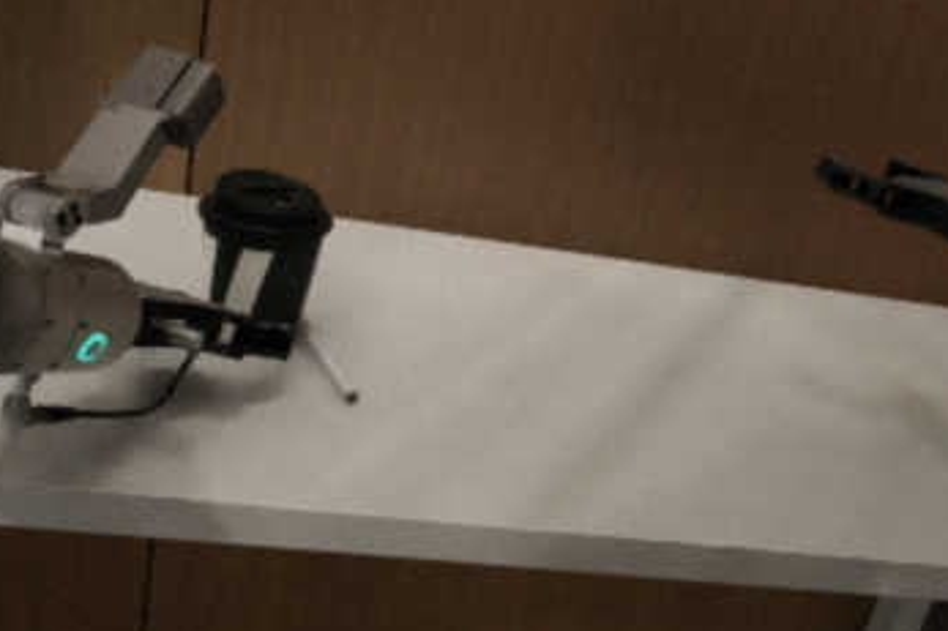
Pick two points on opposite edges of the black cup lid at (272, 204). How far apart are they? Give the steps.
Physical span ~ 8.0 cm
Endpoints: (197, 204), (322, 204)
Apparent span = 322 - 197 = 125 px
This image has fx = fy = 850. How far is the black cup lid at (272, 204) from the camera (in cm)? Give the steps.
Distance from the camera = focal length * physical span / apparent span = 850 * 8.0 / 125 = 54.4 cm
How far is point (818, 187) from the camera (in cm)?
95.8
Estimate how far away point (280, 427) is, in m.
0.494
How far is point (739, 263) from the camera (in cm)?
97.6
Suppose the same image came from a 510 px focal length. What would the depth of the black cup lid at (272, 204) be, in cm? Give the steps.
Distance from the camera = focal length * physical span / apparent span = 510 * 8.0 / 125 = 32.6 cm
